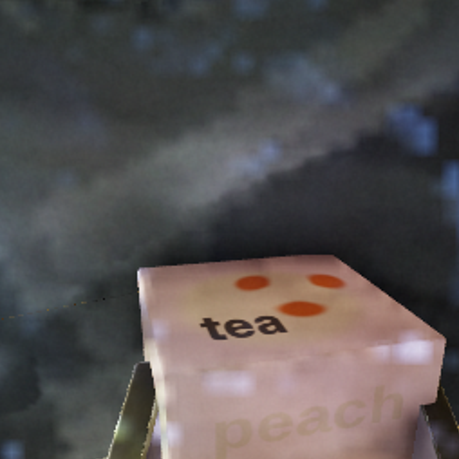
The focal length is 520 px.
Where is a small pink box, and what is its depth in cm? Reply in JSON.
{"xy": [264, 342], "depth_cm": 9.6}
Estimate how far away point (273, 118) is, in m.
0.13
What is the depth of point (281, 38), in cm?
12.3
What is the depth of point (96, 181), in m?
0.14
